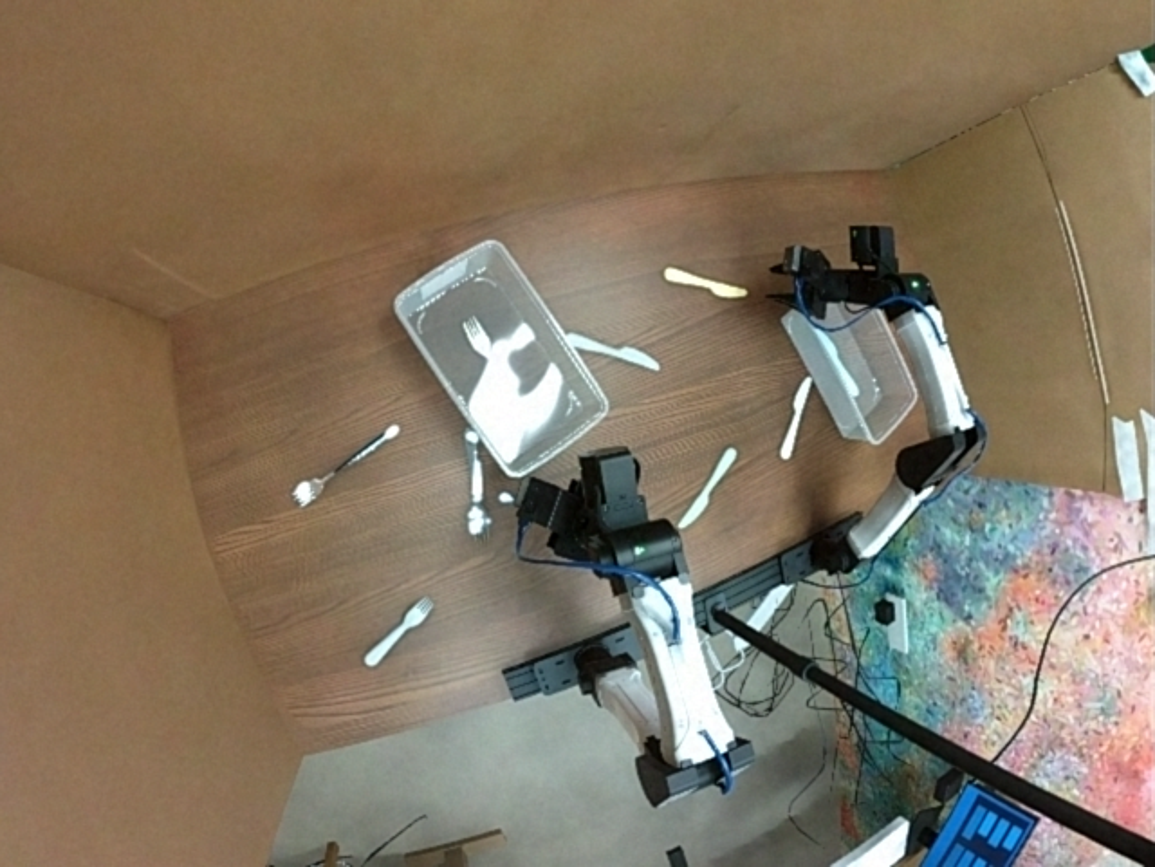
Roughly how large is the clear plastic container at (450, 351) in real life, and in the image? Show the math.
Actual size ≈ 32.2 cm
Edges: (440, 266), (563, 447)
Apparent size = √((563 − 440)² + (447 − 266)²) = 219 px
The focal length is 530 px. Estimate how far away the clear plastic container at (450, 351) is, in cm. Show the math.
Distance = focal length × actual size ÷ apparent size = 530 × 32.2 ÷ 219 = 77.9 cm
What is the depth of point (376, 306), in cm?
78.4
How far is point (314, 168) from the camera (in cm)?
48.2
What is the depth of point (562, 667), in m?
0.83
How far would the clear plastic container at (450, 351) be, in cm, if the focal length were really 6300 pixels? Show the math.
Distance = focal length × actual size ÷ apparent size = 6300 × 32.2 ÷ 219 = 926.3 cm
